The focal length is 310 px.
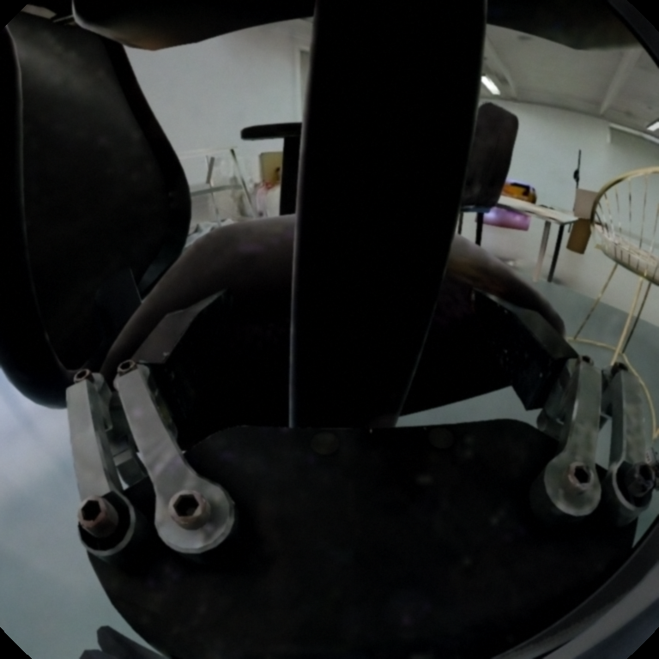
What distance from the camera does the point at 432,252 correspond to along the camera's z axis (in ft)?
0.31

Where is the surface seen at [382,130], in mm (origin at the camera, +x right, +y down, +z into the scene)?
(15, -55, 71)

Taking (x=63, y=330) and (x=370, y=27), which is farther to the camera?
(x=63, y=330)

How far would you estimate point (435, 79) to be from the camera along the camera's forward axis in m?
0.06

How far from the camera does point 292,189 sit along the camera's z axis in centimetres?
58.1

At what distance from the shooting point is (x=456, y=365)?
0.21 m

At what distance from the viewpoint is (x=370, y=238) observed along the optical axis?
0.293ft

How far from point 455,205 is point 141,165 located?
503mm

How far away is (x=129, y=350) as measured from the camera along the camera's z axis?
0.22 metres

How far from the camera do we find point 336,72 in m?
0.06

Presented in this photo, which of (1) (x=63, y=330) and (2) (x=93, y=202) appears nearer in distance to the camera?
(1) (x=63, y=330)

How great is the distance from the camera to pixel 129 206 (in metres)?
0.36

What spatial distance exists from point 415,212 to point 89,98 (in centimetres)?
50.8

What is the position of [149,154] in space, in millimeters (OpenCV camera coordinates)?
(-309, -300, 403)

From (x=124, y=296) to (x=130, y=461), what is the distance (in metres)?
0.42

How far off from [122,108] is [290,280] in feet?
1.55

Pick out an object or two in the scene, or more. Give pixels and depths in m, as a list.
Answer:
- gold wire chair [617,260]: 0.540 m

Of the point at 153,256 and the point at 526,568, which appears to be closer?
the point at 526,568
